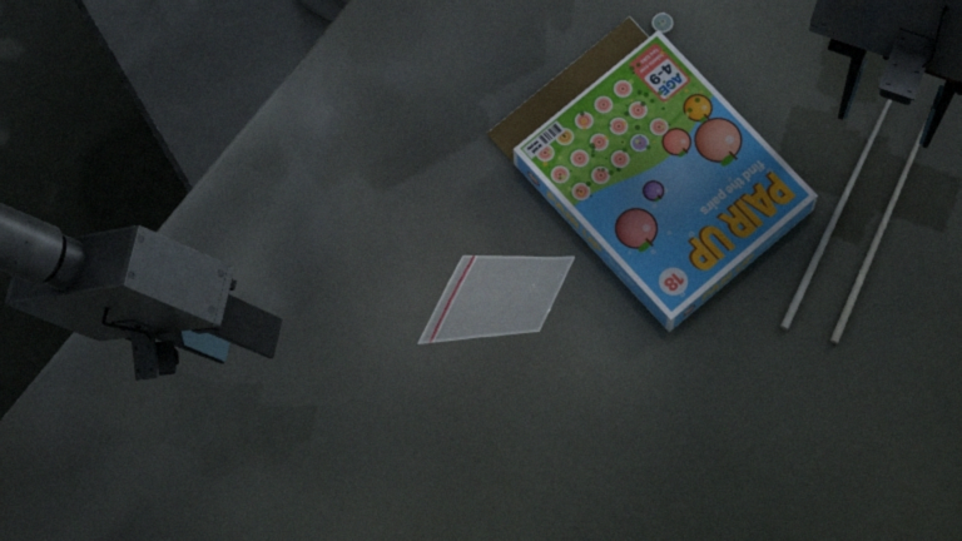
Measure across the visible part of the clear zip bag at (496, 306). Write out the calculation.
Real size ~ 6.5 cm
Edges: (491, 255), (499, 335)
Apparent size = sqrt((499 - 491)**2 + (335 - 255)**2) = 80 px
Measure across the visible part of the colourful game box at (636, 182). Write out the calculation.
Real size ~ 15.6 cm
Edges: (580, 235), (726, 100)
Apparent size = sqrt((726 - 580)**2 + (235 - 100)**2) = 199 px
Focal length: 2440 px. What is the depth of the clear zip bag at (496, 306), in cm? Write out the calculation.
Depth = focal length * real size / apparent size = 2440 * 6.5 / 80 = 198.2 cm
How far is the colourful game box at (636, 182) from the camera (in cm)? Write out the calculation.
Depth = focal length * real size / apparent size = 2440 * 15.6 / 199 = 191.3 cm
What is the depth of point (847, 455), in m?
1.850
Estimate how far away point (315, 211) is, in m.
1.923
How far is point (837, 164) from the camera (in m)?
1.919
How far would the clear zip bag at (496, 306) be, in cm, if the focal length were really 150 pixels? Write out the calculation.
Depth = focal length * real size / apparent size = 150 * 6.5 / 80 = 12.2 cm
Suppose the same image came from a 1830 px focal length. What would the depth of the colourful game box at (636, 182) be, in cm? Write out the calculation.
Depth = focal length * real size / apparent size = 1830 * 15.6 / 199 = 143.5 cm
